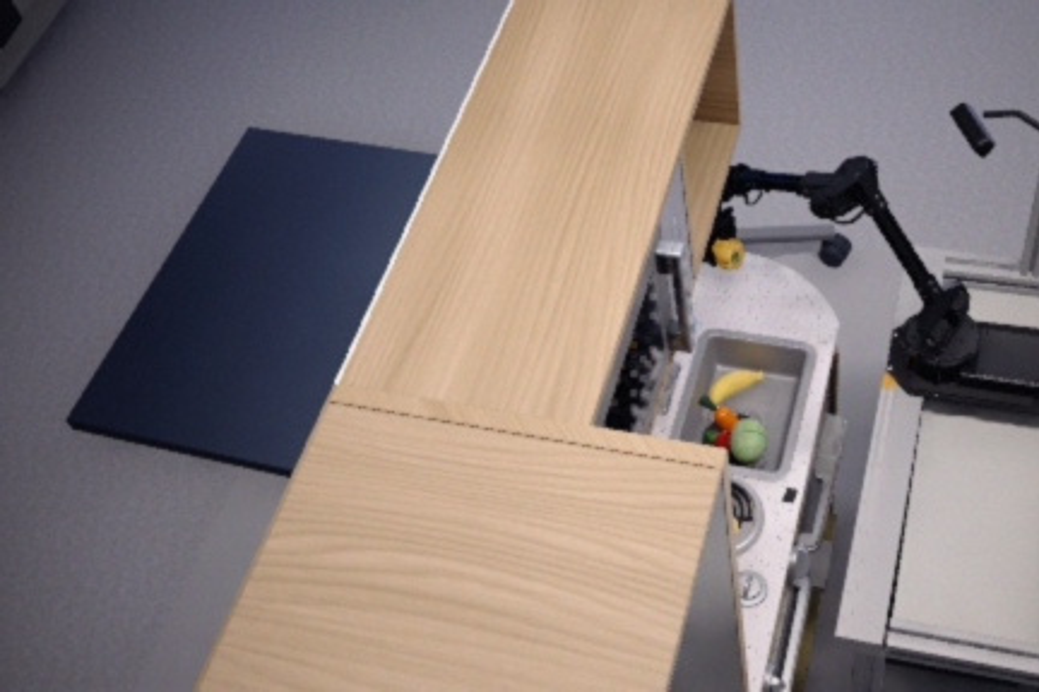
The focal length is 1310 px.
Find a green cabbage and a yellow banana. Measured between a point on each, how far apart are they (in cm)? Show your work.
Green cabbage: at (741, 440), depth: about 197.7 cm
Yellow banana: at (729, 383), depth: about 209.4 cm
Difference across the image: about 8.4 cm
Depth difference = 209.4 - 197.7 = 11.7 cm
Total distance = sqrt(difference across the image^2 + depth difference^2) = sqrt(8.4^2 + 11.7^2) = 14.4 cm
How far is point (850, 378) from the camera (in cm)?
269.3
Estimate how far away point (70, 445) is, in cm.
282.4
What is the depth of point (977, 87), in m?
3.13
